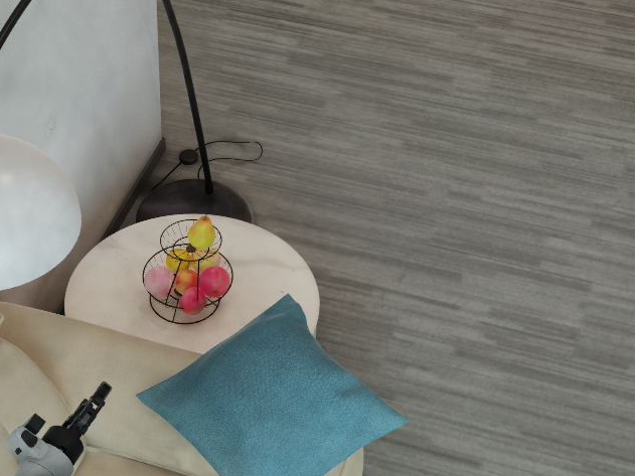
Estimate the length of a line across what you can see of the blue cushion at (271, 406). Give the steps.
Physical size ≈ 37.1 cm
Opposite edges: (220, 342), (325, 474)
Size in pixels = sqrt((325 - 220)^2 + (474 - 342)^2) = 169 px
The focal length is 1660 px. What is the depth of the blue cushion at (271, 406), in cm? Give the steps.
Distance from the camera = focal length * physical size / size in pixels = 1660 * 37.1 / 169 = 364.4 cm
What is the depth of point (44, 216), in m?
3.143
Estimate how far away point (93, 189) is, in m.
4.800
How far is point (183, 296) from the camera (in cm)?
428.1
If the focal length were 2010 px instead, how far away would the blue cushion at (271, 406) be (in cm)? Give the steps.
Distance from the camera = focal length * physical size / size in pixels = 2010 * 37.1 / 169 = 441.2 cm
